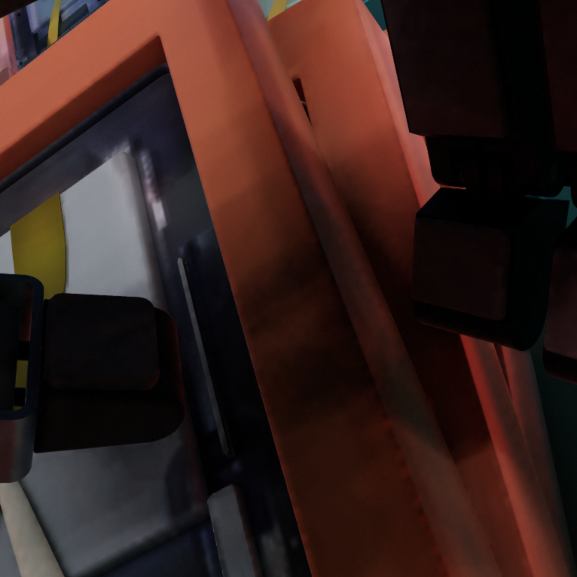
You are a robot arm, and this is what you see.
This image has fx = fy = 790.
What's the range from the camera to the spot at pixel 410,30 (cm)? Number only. 15.2
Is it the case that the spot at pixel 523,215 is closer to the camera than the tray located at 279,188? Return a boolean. true
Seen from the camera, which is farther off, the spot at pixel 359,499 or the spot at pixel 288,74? spot at pixel 288,74
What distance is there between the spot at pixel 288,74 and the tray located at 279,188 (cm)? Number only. 7.9
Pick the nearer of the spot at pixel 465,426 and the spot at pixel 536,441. spot at pixel 465,426
